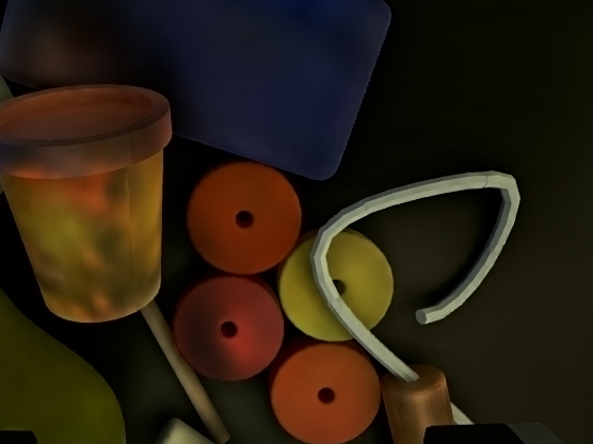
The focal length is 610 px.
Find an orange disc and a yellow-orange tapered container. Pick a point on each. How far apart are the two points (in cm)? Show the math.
Orange disc: pixel (215, 229), depth ≈ 18.9 cm
Yellow-orange tapered container: pixel (86, 190), depth ≈ 14.3 cm
Offset across the image ≈ 3.2 cm
Depth offset = 18.9 − 14.3 = 4.6 cm
Straight-line distance = √(offset across the image² + depth offset²) = √(3.2² + 4.6²) = 5.6 cm
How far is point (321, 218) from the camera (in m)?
0.199
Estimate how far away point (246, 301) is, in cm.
19.3
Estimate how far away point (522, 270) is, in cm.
20.0
